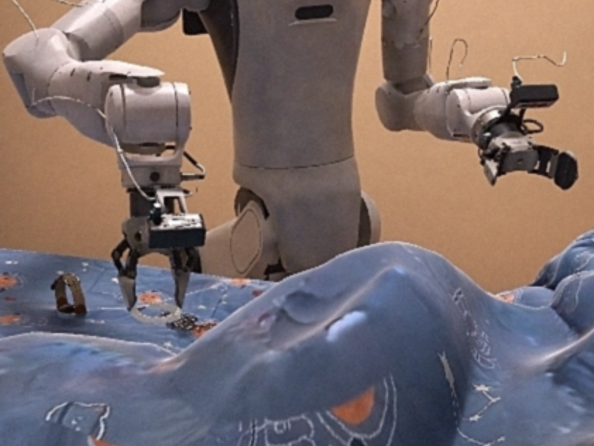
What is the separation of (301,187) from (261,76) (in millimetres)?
202

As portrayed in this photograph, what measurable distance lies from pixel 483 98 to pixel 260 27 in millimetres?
392

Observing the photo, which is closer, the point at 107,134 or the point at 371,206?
the point at 107,134

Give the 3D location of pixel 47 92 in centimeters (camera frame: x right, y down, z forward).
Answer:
(-34.9, -18.2, 142.9)

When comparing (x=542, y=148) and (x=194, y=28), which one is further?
(x=194, y=28)

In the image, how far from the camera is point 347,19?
1754 millimetres

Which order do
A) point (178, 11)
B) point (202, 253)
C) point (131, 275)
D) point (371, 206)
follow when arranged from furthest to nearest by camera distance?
point (202, 253) > point (371, 206) > point (178, 11) > point (131, 275)

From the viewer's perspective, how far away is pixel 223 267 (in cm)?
203.4

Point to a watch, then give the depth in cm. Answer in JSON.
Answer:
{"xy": [59, 294], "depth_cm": 147.5}

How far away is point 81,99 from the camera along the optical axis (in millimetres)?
1354

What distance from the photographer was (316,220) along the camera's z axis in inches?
71.42

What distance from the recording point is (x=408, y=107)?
1.979 metres

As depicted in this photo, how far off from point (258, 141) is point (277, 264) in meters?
0.227

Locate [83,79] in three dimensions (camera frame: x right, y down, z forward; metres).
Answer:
(-0.280, -0.188, 1.345)

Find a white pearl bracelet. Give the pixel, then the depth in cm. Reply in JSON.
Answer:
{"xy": [155, 319], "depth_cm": 127.3}

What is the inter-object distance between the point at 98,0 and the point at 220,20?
0.738 feet

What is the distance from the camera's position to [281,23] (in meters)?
1.708

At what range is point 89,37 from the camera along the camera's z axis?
62.13 inches

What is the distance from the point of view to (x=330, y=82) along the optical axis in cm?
179.6
